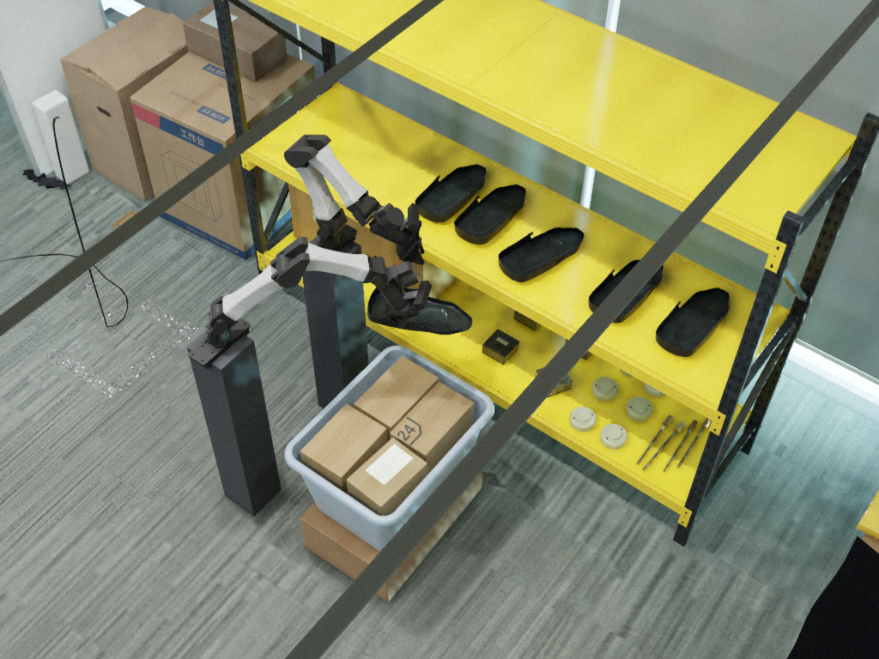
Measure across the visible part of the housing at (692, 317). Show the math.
True size ~ 15.0 cm
Edge pixels: (676, 304), (712, 335)
Size in the image = sqrt((712 - 676)**2 + (335 - 304)**2) = 48 px
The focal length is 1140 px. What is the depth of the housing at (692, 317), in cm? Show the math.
Distance = focal length * true size / size in the image = 1140 * 15.0 / 48 = 356.2 cm
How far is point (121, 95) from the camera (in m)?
4.550
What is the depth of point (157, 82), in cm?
447.8
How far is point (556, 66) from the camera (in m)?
3.214
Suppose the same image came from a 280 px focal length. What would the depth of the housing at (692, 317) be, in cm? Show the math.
Distance = focal length * true size / size in the image = 280 * 15.0 / 48 = 87.5 cm
